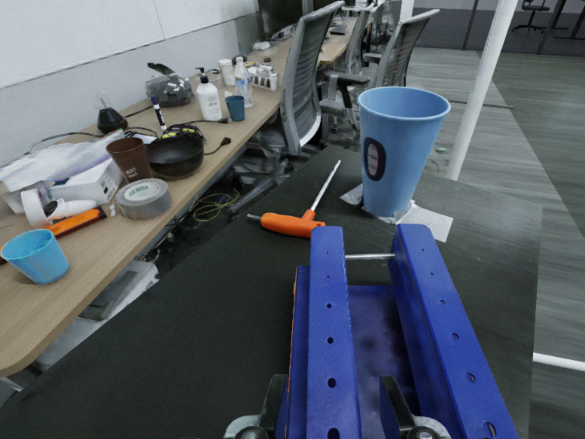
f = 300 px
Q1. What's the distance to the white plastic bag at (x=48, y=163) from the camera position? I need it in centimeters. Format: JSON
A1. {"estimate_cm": 81.8}

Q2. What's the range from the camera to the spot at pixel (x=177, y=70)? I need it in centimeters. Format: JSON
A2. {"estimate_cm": 162.6}

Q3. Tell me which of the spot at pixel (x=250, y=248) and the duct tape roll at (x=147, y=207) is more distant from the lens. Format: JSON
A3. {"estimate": "duct tape roll at (x=147, y=207)"}

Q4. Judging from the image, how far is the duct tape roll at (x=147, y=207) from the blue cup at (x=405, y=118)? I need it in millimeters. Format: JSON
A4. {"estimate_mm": 668}

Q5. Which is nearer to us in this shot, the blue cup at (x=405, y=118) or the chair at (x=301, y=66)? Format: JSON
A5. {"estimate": "blue cup"}

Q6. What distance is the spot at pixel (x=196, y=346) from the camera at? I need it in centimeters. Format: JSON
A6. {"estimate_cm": 26.0}

